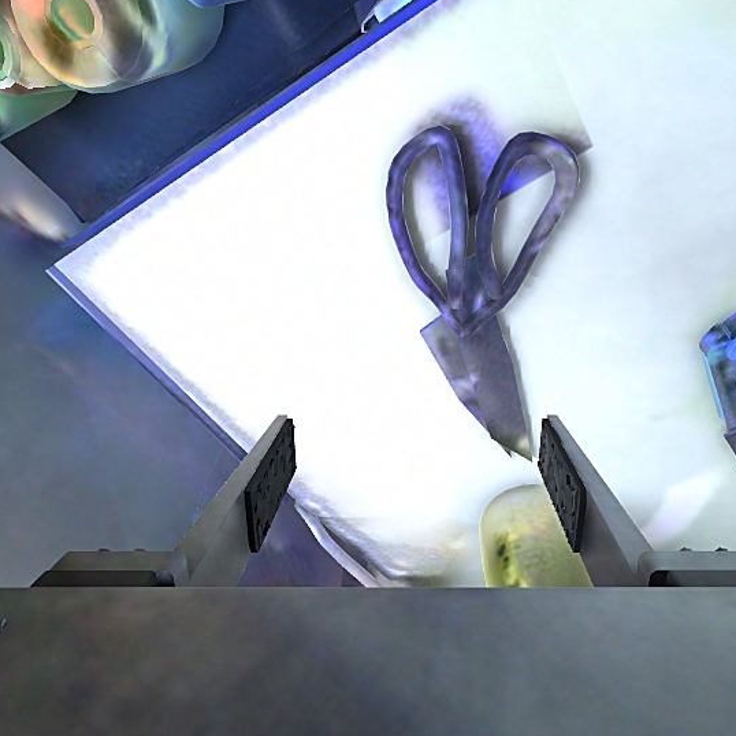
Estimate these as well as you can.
sideways offset the blue thread snips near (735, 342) vs gripper Answer: right by 169 millimeters
Lateral shift needed to align the end effector with the purple scissors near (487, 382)? Answer: right by 39 millimeters
Going 200 millimeters along the direction the fingers point: short of the purple scissors still? Answer: no
